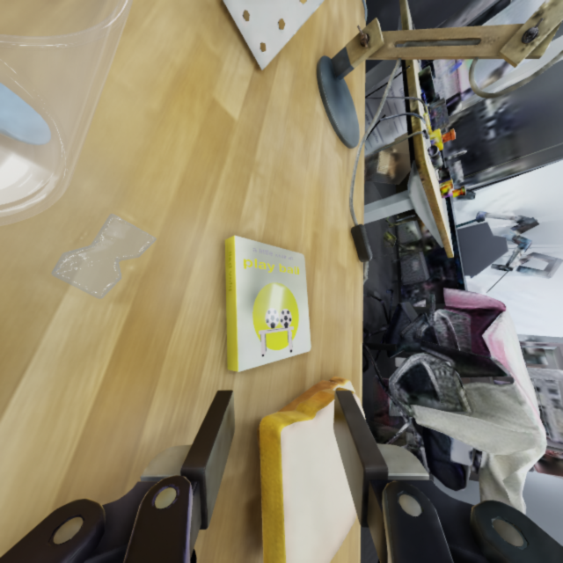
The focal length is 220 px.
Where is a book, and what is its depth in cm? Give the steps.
Location: (273, 320)
Opposite edges: (267, 244), (269, 363)
Apparent size = sqrt((269 - 267)^2 + (363 - 244)^2) = 119 px
Real size: about 9.9 cm
Distance from the camera = focal length * real size / apparent size = 220 * 9.9 / 119 = 18.3 cm
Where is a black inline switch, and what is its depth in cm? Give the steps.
Location: (363, 251)
Opposite edges: (356, 225), (366, 261)
Apparent size = sqrt((366 - 356)^2 + (261 - 225)^2) = 37 px
Real size: about 6.3 cm
Distance from the camera = focal length * real size / apparent size = 220 * 6.3 / 37 = 37.5 cm
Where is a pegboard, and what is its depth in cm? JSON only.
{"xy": [265, 32], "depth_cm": 21.2}
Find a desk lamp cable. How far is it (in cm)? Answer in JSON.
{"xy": [353, 180], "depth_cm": 36.2}
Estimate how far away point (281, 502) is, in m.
0.13
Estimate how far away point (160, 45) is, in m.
0.15
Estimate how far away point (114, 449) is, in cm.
10.7
